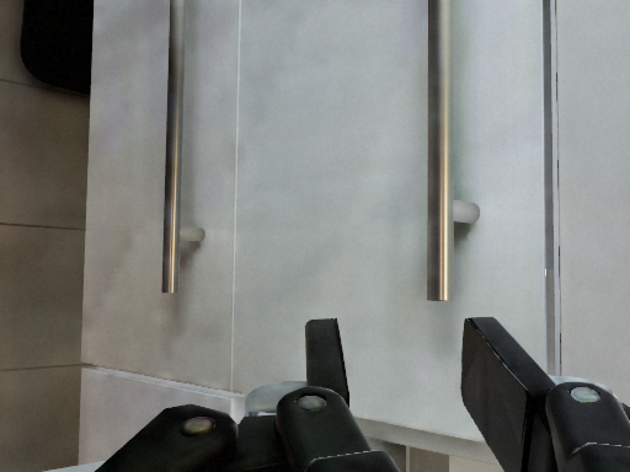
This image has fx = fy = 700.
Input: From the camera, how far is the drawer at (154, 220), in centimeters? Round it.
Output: 58 centimeters
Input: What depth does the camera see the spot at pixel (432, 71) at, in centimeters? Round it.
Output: 33 centimeters
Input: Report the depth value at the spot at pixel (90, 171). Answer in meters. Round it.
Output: 0.67 meters
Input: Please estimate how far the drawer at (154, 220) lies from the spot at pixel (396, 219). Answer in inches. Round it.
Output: 10 inches
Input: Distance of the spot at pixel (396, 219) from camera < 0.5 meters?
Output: Yes
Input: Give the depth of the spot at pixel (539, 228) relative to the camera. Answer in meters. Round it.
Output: 0.32 meters
